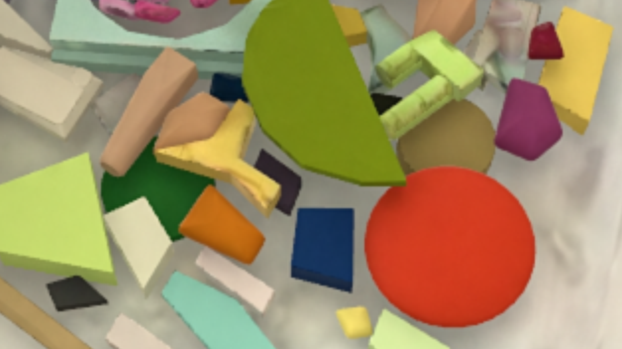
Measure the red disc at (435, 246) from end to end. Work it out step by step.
Physical span ≈ 4.7 cm
Edge pixels: (364, 246), (534, 246)
Span in pixels = 534 - 364 = 170 px
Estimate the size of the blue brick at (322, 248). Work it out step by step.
Physical span ≈ 2.1 cm
Edge pixels: (321, 285), (325, 208)
Span in pixels = √((325 - 321)² + (285 - 208)²) = 77 px
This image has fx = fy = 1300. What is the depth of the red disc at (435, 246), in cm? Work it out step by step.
Depth = focal length × physical span / span in pixels = 1300 × 4.7 / 170 = 35.9 cm
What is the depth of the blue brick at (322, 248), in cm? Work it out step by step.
Depth = focal length × physical span / span in pixels = 1300 × 2.1 / 77 = 35.5 cm
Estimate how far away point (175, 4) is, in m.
0.390
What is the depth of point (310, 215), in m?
0.360
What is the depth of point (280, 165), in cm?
36.8
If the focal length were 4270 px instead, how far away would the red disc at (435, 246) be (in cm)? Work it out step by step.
Depth = focal length × physical span / span in pixels = 4270 × 4.7 / 170 = 118.1 cm
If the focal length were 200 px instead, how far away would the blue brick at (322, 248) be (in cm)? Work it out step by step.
Depth = focal length × physical span / span in pixels = 200 × 2.1 / 77 = 5.5 cm
